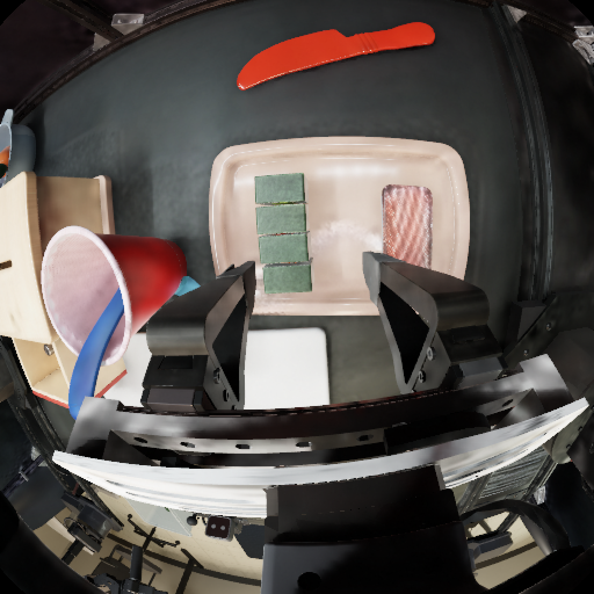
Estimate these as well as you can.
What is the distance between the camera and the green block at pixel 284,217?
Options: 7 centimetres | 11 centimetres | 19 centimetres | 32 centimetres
19 centimetres
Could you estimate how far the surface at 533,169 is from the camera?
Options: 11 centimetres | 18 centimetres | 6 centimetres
18 centimetres
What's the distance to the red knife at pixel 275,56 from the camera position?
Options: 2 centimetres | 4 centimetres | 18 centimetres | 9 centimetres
18 centimetres
